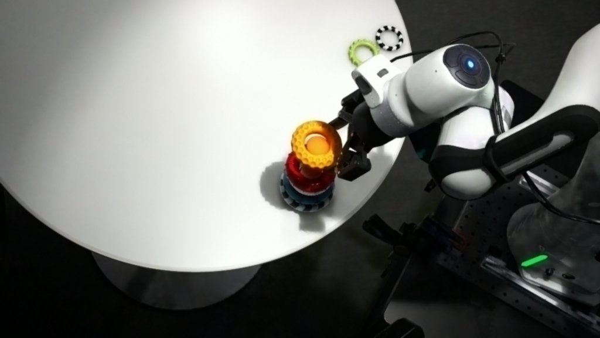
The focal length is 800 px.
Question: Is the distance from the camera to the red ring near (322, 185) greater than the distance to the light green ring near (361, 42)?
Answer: no

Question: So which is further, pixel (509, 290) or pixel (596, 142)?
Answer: pixel (509, 290)

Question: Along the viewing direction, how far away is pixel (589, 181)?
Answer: 1.27 meters

